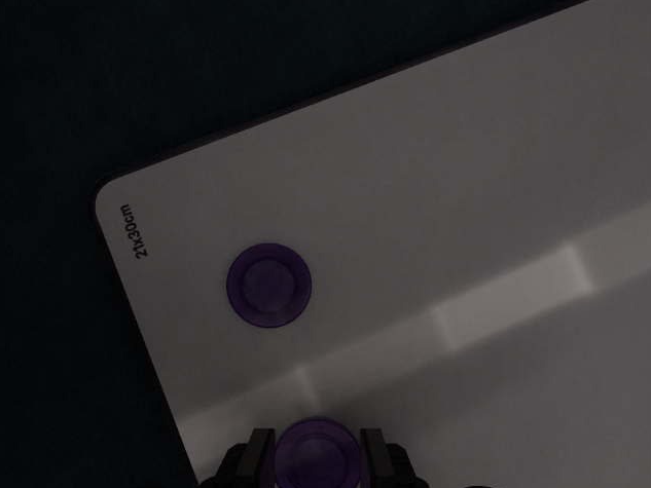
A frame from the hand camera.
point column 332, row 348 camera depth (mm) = 182
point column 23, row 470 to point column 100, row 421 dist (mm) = 34
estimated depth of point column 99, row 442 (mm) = 188
